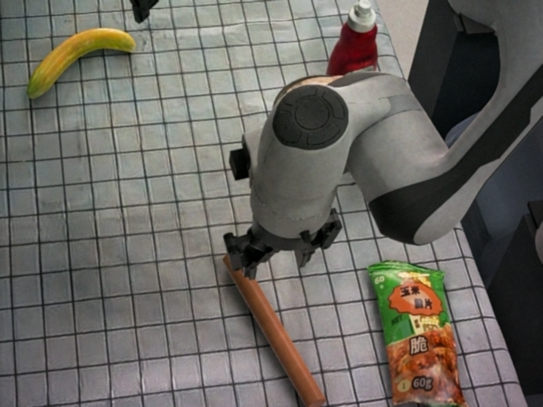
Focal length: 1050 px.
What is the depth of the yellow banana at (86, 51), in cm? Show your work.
Physical size ≈ 16.3 cm
Opposite edges: (30, 78), (125, 33)
Size in pixels = √((125 - 30)² + (78 - 33)²) = 105 px
Distance from the camera = focal length · physical size / size in pixels = 1050 · 16.3 / 105 = 163.0 cm
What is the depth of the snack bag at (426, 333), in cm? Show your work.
Physical size ≈ 9.1 cm
Opposite edges: (384, 341), (451, 329)
Size in pixels = √((451 - 384)² + (341 - 329)²) = 68 px
Distance from the camera = focal length · physical size / size in pixels = 1050 · 9.1 / 68 = 140.5 cm
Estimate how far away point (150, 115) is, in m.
1.552
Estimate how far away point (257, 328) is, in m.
1.363
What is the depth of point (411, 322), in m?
1.344
